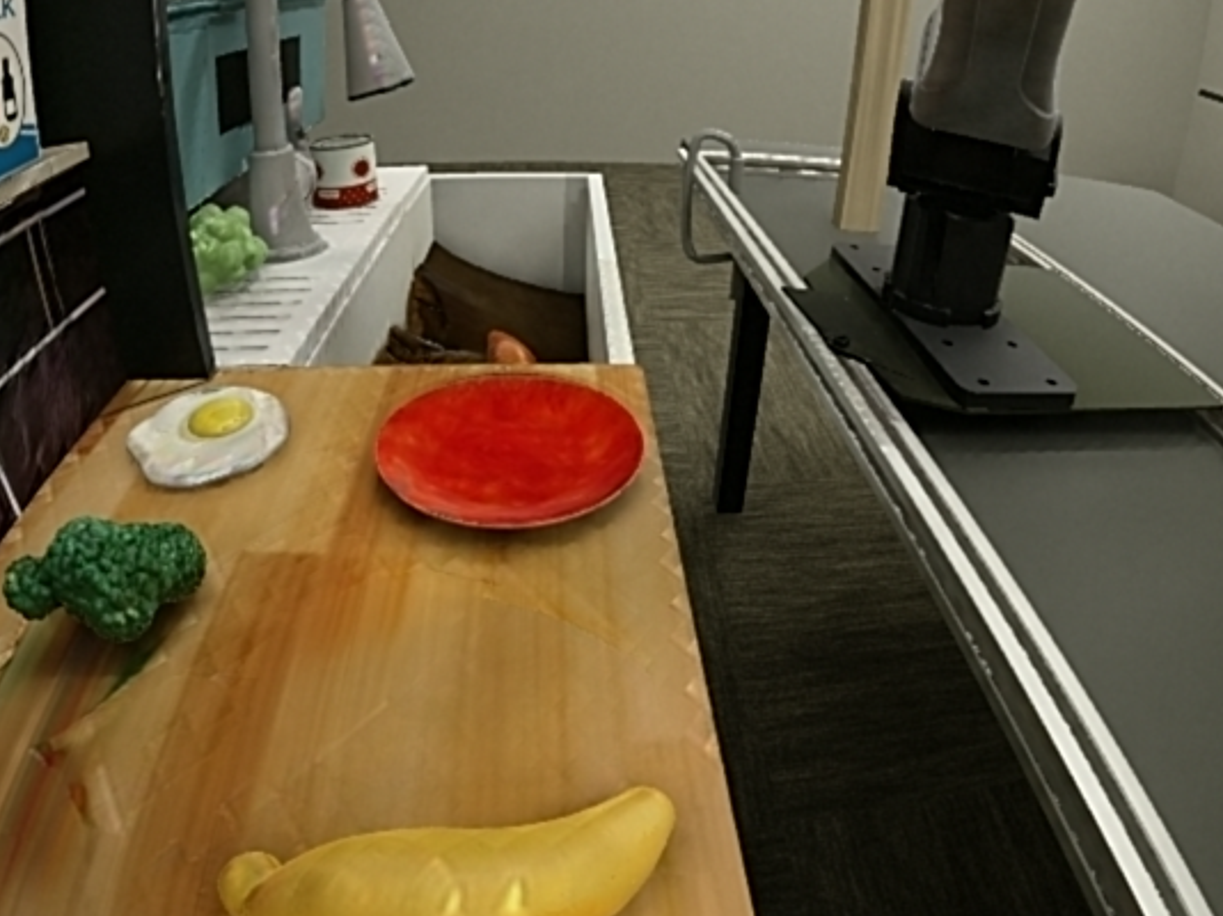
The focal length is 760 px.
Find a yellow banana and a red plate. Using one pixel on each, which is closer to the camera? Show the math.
Yellow banana: at (521, 880), depth ≈ 11.5 cm
Red plate: at (475, 468), depth ≈ 26.7 cm
Comparison: 11.5 < 26.7
Closer to the camera: yellow banana
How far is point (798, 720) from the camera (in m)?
0.818
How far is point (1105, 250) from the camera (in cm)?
66.8
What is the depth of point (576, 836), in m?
0.127
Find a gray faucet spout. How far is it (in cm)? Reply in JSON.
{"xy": [374, 49], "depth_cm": 38.4}
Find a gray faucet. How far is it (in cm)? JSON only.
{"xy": [273, 220], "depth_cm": 42.5}
